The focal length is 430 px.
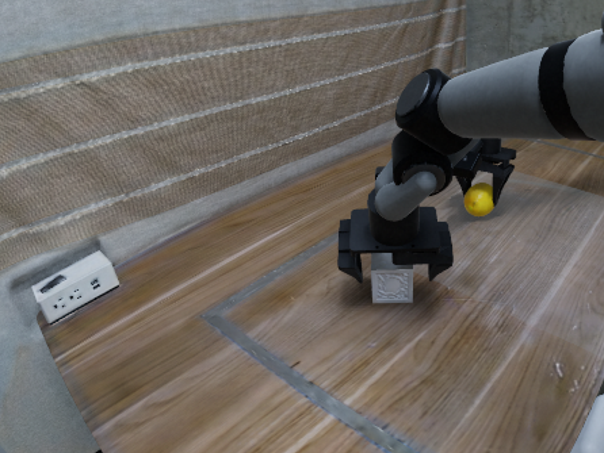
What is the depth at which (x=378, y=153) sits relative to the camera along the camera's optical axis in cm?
109.4

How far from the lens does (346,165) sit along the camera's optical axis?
103.5cm

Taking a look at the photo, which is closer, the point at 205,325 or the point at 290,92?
the point at 205,325

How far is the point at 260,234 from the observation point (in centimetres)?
77.0

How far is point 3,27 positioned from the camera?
0.492m

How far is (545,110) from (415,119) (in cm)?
13.7

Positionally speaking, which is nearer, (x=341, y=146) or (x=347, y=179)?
(x=347, y=179)

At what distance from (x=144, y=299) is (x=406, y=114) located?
1.581 ft

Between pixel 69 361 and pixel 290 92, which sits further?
pixel 290 92

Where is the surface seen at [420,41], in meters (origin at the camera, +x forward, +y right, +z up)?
(1.176, 0.335, 0.559)

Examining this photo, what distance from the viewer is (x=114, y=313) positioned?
0.613m

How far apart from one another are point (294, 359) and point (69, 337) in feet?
1.158

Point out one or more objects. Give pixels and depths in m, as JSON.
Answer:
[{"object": "white power outlet box", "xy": [81, 277], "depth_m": 0.627}]

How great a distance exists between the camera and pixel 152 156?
0.738 meters

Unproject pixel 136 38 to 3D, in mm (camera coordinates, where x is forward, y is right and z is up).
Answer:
(648, -282, 317)

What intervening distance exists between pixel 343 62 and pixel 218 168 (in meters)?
0.407

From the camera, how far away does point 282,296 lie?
0.597m

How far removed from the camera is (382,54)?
3.539 ft
